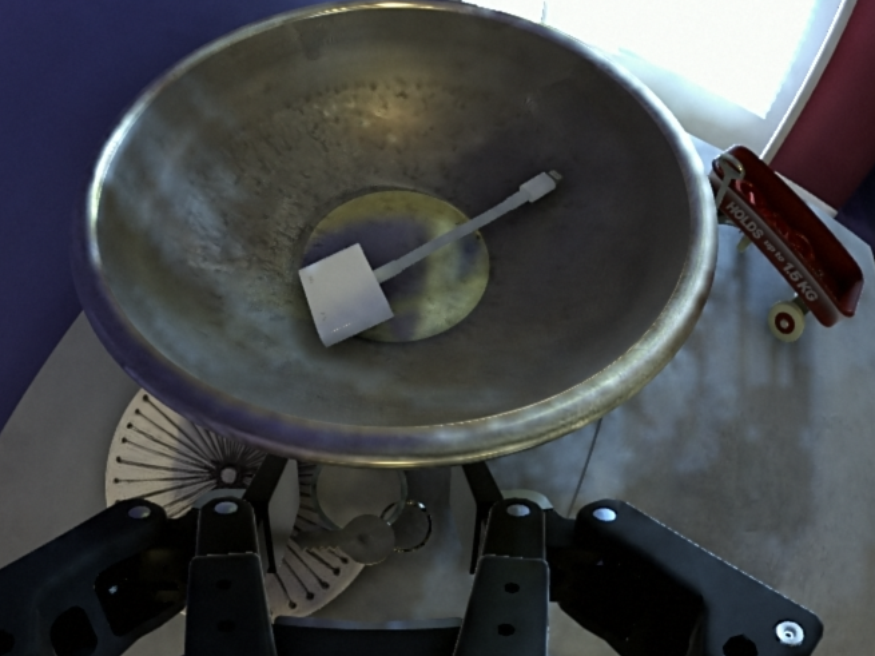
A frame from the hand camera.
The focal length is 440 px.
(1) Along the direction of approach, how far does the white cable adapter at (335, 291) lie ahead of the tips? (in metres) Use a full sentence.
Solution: The forward distance from the fingertips along the approach axis to the white cable adapter at (335, 291) is 0.034m.
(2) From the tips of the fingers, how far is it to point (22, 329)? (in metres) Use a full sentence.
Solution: The distance from the fingertips to point (22, 329) is 0.188m.
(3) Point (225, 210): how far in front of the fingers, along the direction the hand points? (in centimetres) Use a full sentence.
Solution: In the pointing direction, the distance still to close between the jaws and point (225, 210) is 5.2cm.
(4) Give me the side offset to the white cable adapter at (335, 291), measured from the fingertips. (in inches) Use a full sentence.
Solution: The lateral shift required before the jaws line up with the white cable adapter at (335, 291) is 0.6in to the left.
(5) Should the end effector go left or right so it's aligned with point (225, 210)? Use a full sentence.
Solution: Relative to the end effector, point (225, 210) falls on the left.
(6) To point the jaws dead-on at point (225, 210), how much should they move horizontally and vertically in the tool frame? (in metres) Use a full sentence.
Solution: To center point (225, 210) on the tool axis, the gripper moves 0.063m to the left and 0.087m up.
